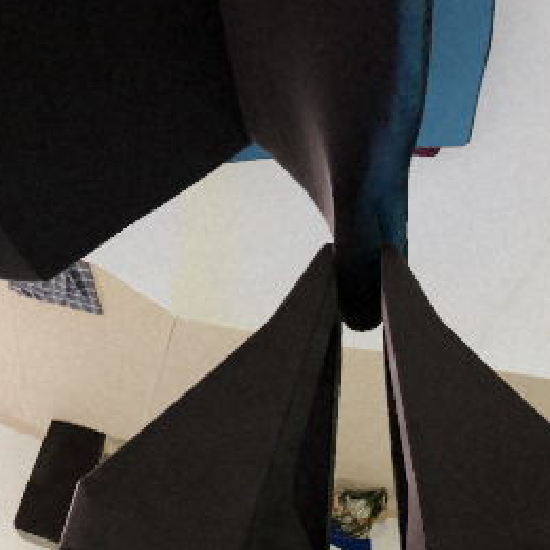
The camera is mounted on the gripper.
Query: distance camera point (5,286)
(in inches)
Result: 72 inches
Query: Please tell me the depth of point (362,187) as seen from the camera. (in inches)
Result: 4 inches
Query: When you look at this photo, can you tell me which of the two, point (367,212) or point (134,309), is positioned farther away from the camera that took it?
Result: point (134,309)
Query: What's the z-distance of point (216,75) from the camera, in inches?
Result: 7 inches
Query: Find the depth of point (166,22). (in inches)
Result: 6 inches
